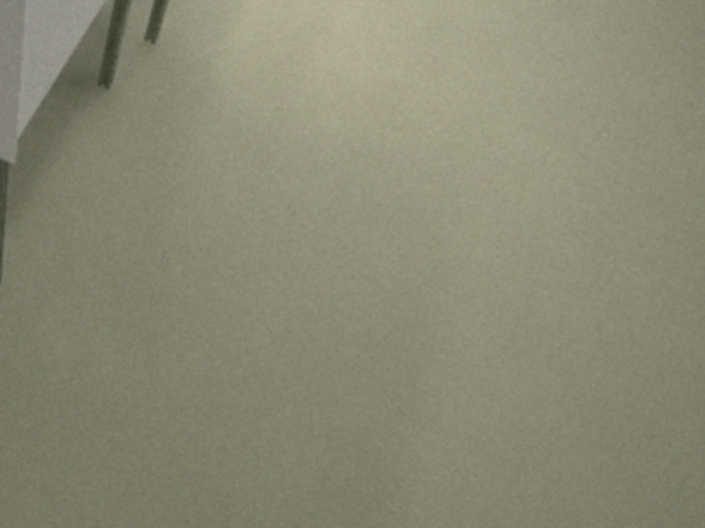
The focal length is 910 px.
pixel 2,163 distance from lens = 1.84 m
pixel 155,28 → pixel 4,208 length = 1.05 m
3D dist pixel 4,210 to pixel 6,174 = 0.15 m
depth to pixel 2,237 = 2.15 m
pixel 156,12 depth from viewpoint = 2.81 m
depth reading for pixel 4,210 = 2.04 m
